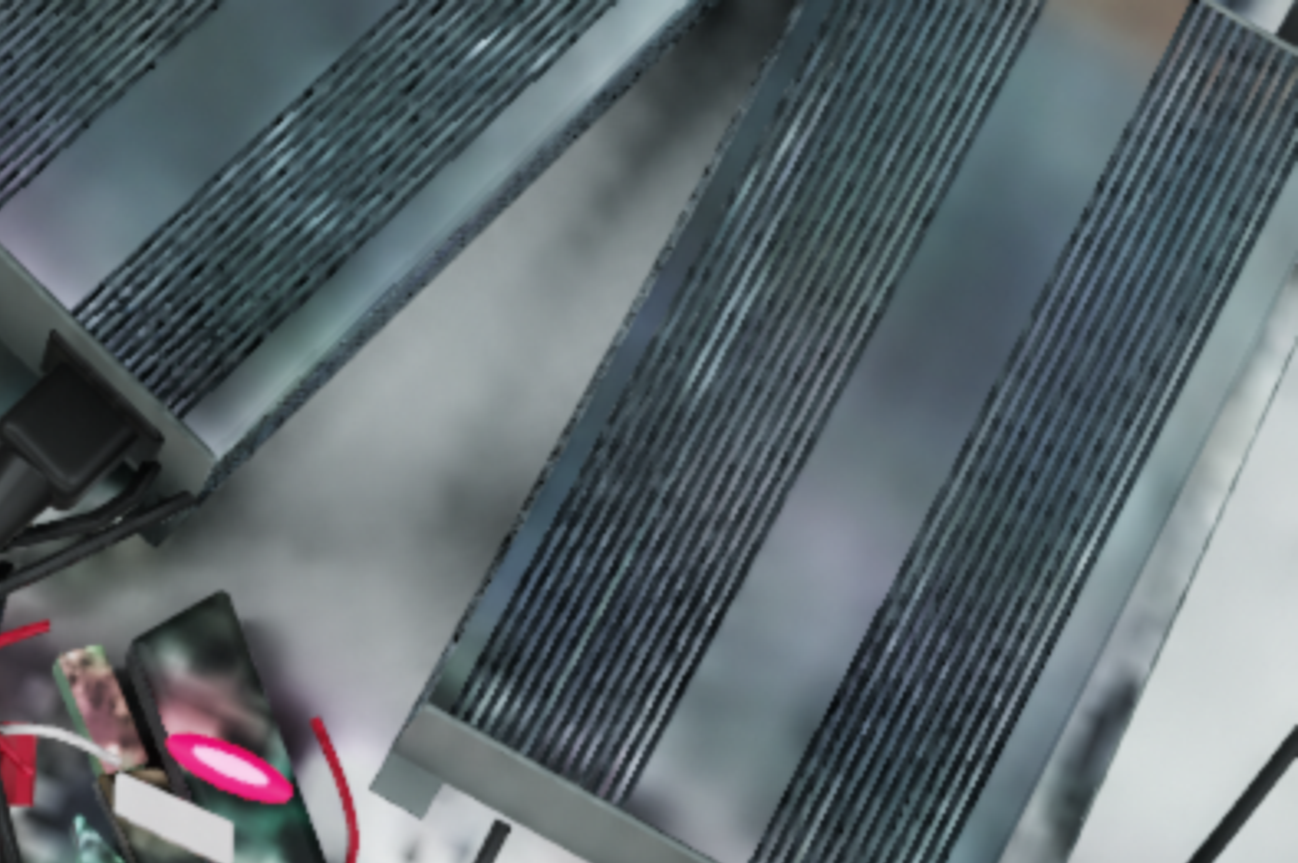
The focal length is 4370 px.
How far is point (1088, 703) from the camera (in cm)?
100.5
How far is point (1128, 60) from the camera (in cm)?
98.7
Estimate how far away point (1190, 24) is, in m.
0.99
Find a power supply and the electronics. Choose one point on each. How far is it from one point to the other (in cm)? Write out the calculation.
Power supply: at (683, 627), depth ≈ 94.2 cm
Electronics: at (238, 828), depth ≈ 94.4 cm
Difference across the image ≈ 10.5 cm
Depth difference = 94.4 - 94.2 = 0.2 cm
Distance = sqrt(difference across the image^2 + depth difference^2) = sqrt(10.5^2 + 0.2^2) = 10.5 cm
